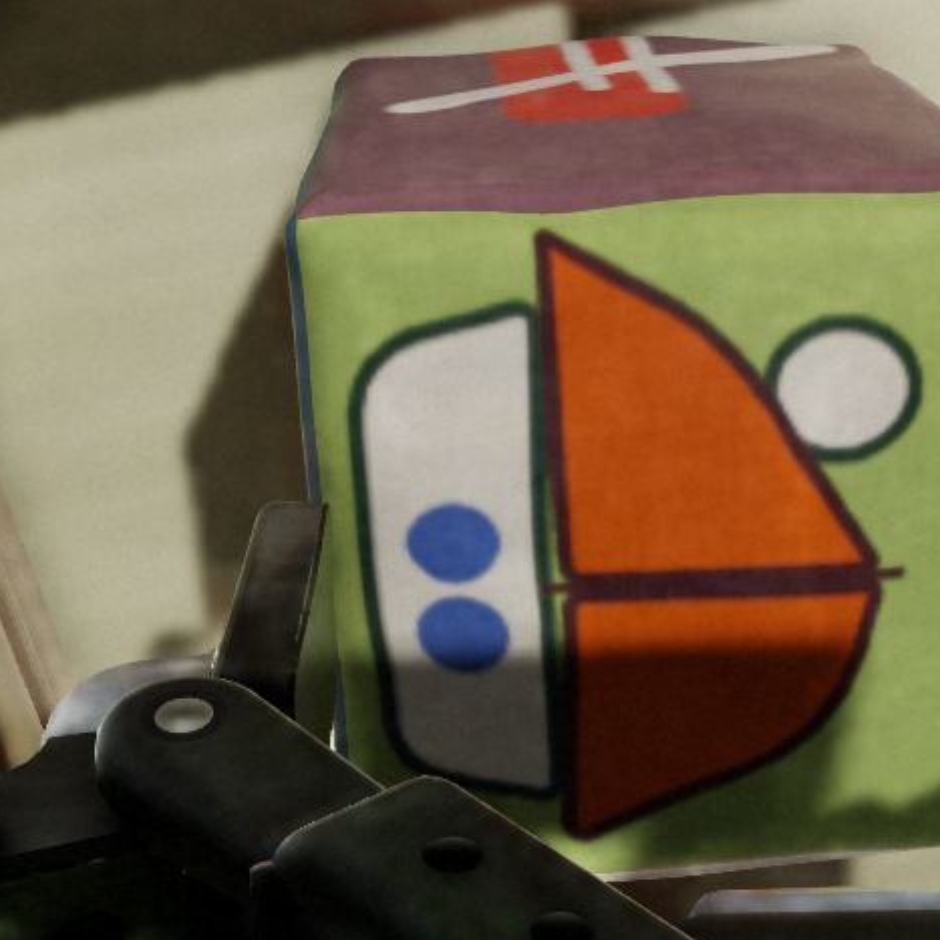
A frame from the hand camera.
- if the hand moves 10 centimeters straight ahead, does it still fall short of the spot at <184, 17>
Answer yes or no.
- No.
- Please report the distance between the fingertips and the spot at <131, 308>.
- 10.1 centimeters.
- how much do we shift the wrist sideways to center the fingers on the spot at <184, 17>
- Left 6.6 centimeters.
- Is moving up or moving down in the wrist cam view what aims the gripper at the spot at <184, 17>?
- Up.
